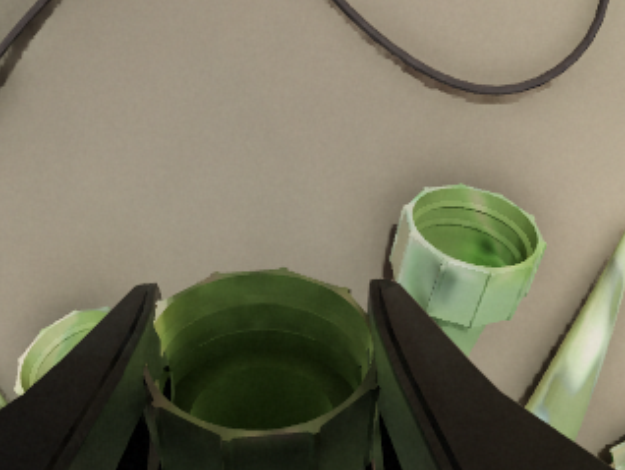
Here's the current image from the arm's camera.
Prompt: Work out how far point (12, 351) is from the camera's viewpoint.
Response: Approx. 0.178 meters.

Prompt: What's the distance to point (519, 229) from the camera position?
Response: Approx. 0.157 meters.

Prompt: Point (152, 124) — depth?
Response: Approx. 0.152 meters.

Prompt: What distance separates point (309, 126) from the camera?
Response: Approx. 0.156 meters.

Prompt: How much distance separates the camera from point (386, 213)?
Response: Approx. 0.168 meters.

Prompt: What's the camera depth reading for point (81, 22)?
Response: Approx. 0.140 meters.

